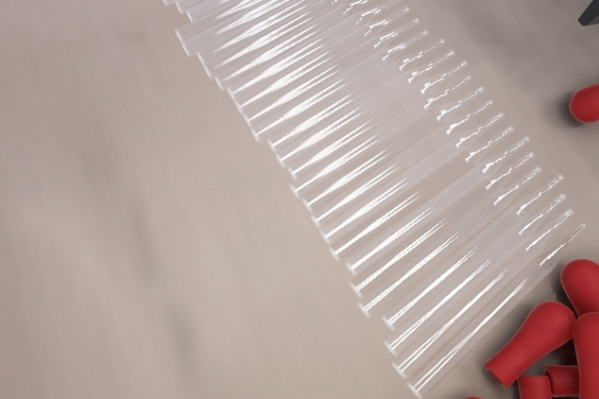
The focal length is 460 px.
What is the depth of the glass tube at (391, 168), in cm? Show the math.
Real size: about 9.6 cm
Endpoints: (313, 222), (493, 99)
Apparent size = sqrt((493 - 313)^2 + (222 - 99)^2) = 218 px
Distance from the camera = focal length * real size / apparent size = 460 * 9.6 / 218 = 20.3 cm
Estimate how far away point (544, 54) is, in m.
0.216
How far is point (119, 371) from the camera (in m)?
0.190
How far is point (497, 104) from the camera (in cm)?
21.0
